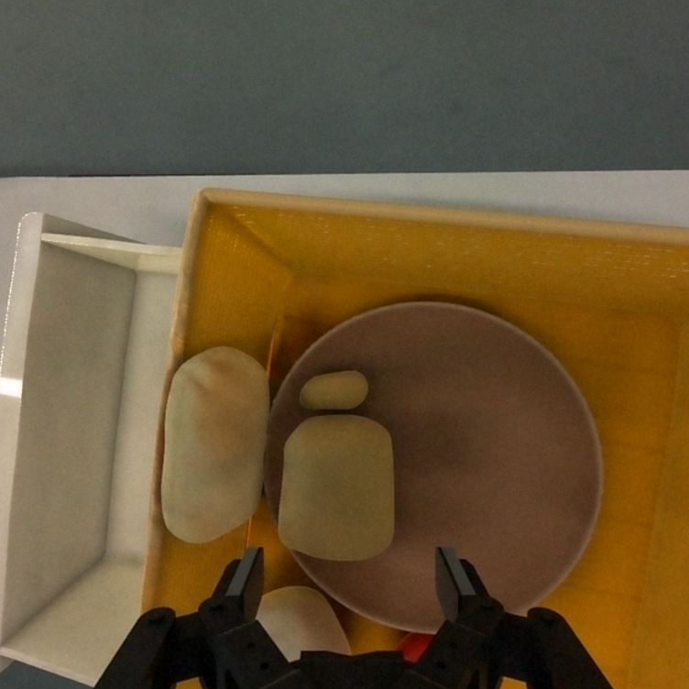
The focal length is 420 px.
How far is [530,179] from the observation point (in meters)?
0.567

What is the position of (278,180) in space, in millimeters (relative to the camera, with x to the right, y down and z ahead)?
(-97, -244, 623)

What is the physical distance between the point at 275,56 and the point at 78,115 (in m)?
0.748

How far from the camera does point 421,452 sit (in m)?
0.271

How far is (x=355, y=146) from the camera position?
134.9 cm

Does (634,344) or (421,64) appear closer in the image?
(634,344)

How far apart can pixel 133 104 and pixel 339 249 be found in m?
1.621

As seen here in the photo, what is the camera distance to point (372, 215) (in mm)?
218

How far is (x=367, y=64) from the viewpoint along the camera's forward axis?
1.337 m

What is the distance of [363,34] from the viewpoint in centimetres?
133.7

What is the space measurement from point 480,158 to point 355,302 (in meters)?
1.215

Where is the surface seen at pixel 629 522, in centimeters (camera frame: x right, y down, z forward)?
(17.4, 10.9, 25.7)

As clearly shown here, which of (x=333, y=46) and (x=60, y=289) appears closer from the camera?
(x=60, y=289)

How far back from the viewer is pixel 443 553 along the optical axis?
0.181 m

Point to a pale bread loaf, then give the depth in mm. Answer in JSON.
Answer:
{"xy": [202, 436], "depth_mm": 229}

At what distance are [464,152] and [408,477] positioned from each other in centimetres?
127.0

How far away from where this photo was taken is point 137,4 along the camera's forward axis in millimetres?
1459

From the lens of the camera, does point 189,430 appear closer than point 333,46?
Yes

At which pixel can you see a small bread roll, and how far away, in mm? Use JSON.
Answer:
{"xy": [320, 388], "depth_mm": 252}
